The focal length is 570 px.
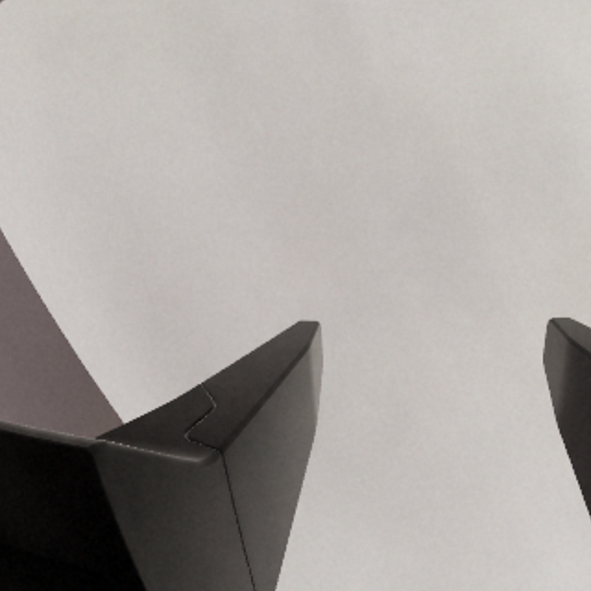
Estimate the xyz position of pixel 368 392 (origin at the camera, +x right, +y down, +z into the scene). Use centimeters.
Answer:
(2.7, 3.8, 22.0)

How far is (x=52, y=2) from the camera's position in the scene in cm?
20.0

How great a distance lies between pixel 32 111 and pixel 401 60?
151mm

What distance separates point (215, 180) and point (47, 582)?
177mm

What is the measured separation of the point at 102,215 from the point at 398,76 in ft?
0.41

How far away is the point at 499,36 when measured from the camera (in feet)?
0.58

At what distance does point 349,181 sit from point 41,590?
175 millimetres

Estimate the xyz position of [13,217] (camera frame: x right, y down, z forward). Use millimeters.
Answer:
(-122, -28, 225)

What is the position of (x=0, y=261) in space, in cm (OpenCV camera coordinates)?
(-36.3, -2.6, 64.5)

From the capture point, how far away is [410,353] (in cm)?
21.3

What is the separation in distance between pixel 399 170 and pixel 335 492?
5.32 inches

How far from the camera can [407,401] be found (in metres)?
0.22

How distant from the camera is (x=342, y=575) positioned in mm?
247

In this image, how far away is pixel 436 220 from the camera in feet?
0.65

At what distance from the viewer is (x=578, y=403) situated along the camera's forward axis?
0.09 metres

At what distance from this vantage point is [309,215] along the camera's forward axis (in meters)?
0.20

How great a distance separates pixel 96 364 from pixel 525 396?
0.574 feet

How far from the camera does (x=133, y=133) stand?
8.17 inches
